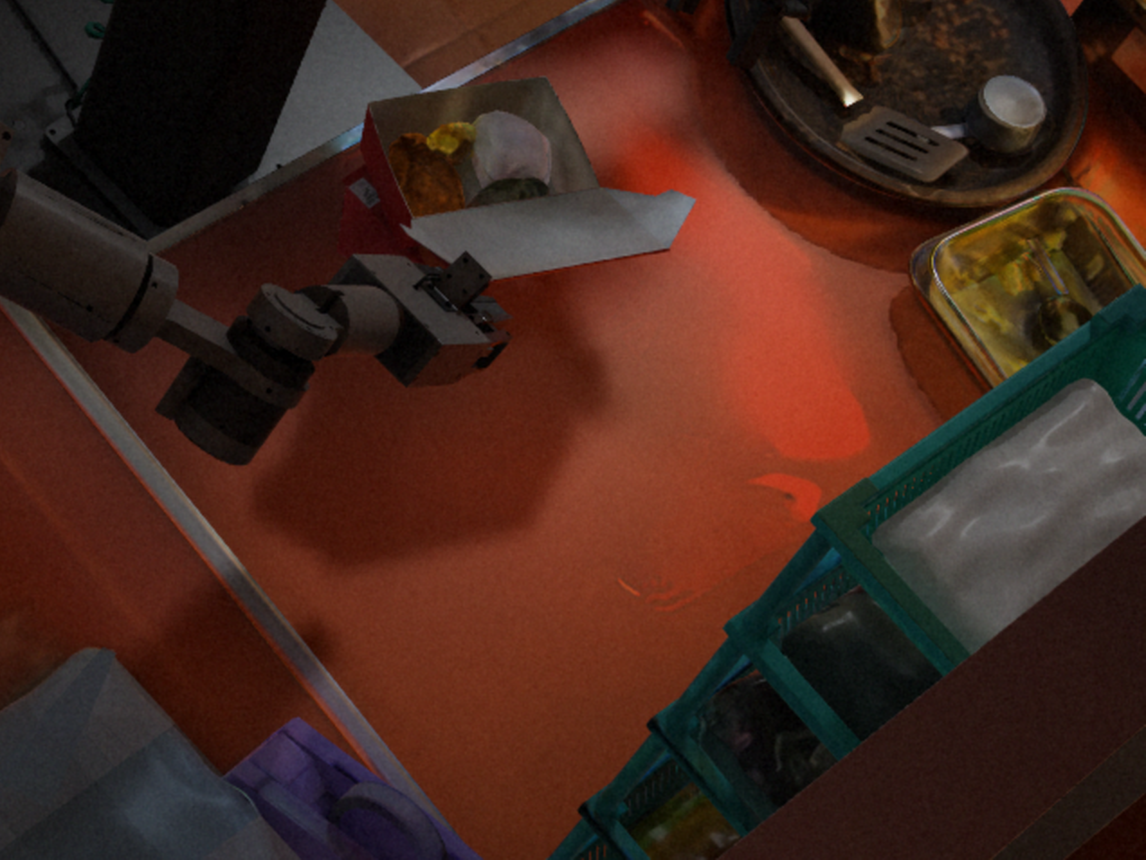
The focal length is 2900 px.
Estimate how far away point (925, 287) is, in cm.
251.4
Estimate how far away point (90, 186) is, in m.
2.79
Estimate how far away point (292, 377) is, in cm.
179.6
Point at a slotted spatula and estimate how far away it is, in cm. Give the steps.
Position in the image: (937, 157)
Edges: (854, 120), (949, 167)
Apparent span = √((949 − 854)² + (167 − 120)²) = 106 px
True span ≈ 9.7 cm
Distance from the camera = focal length × true span ÷ apparent span = 2900 × 9.7 ÷ 106 = 265.4 cm
